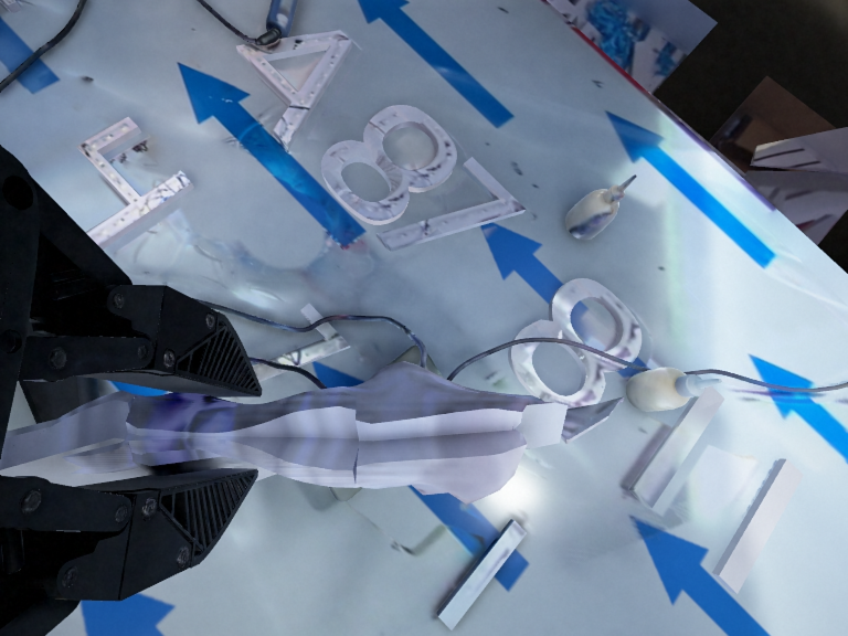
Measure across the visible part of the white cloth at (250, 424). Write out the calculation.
Physical span ~ 17.7 cm
Edges: (63, 416), (575, 439)
Span in pixels = sqrt((575 - 63)**2 + (439 - 416)**2) = 513 px
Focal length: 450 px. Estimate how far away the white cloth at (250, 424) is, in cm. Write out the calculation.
Distance = focal length * physical span / span in pixels = 450 * 17.7 / 513 = 15.5 cm
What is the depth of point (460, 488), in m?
0.156
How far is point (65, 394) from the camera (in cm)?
36.1
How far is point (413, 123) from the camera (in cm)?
51.2
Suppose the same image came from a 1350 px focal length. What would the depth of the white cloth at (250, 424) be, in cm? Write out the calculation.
Distance = focal length * physical span / span in pixels = 1350 * 17.7 / 513 = 46.6 cm
